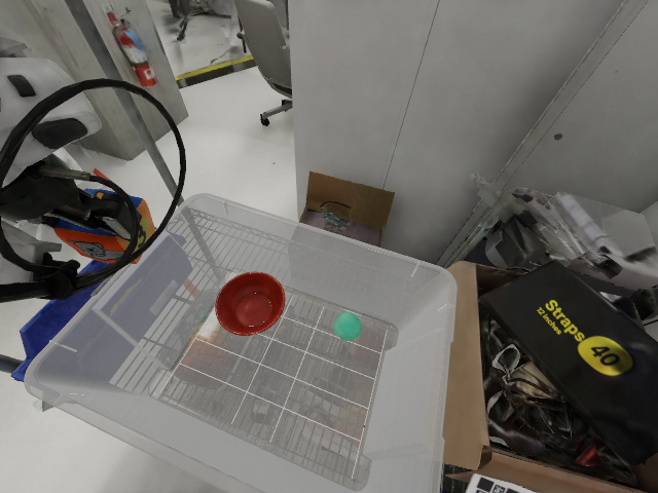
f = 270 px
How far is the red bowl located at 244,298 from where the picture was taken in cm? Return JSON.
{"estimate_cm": 69.6}

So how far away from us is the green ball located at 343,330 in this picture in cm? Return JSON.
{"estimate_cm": 61.3}

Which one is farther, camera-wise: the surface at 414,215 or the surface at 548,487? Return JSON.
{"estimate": "surface at 414,215"}

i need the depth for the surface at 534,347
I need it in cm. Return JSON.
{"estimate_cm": 42.5}

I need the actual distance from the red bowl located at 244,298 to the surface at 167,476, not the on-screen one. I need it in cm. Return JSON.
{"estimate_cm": 90.0}

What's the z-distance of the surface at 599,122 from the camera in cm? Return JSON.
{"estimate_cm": 82.3}

